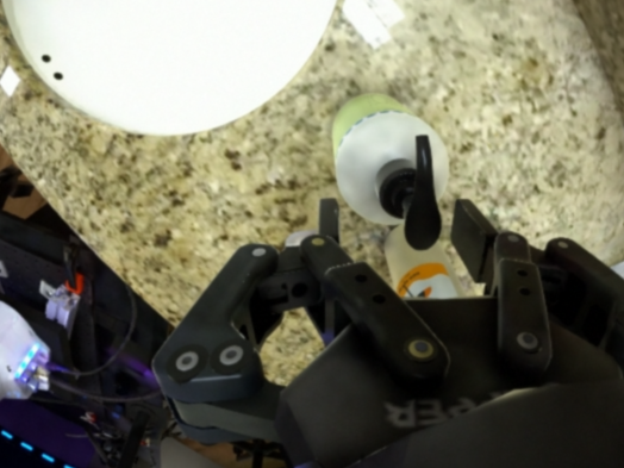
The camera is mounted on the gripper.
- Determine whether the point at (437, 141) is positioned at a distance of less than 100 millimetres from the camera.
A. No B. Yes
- A.
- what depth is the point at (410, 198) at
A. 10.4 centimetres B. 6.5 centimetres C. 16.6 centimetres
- C.
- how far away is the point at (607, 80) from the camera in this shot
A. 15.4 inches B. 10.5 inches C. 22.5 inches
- B.
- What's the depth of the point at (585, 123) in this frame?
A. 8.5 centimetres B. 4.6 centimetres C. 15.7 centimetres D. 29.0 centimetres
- D.
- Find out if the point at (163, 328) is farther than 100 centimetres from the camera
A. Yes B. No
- B.
